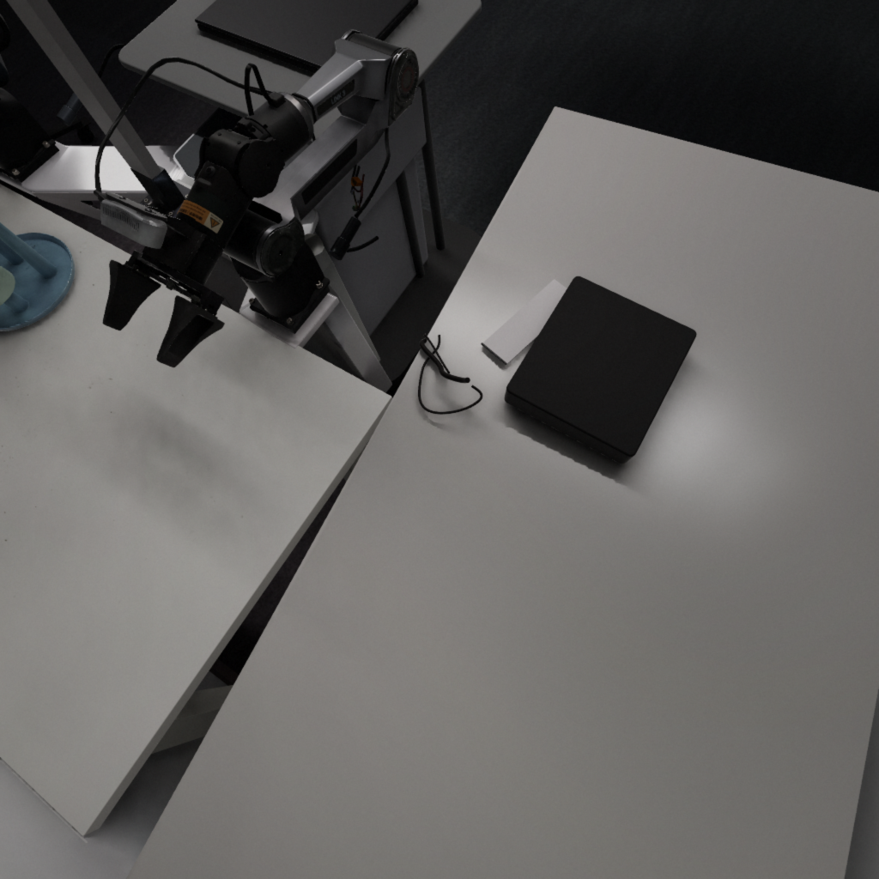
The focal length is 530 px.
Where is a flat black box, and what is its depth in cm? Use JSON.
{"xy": [607, 391], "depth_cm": 66.1}
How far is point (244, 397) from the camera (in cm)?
72.8
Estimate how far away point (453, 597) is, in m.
0.619
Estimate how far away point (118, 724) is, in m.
0.588
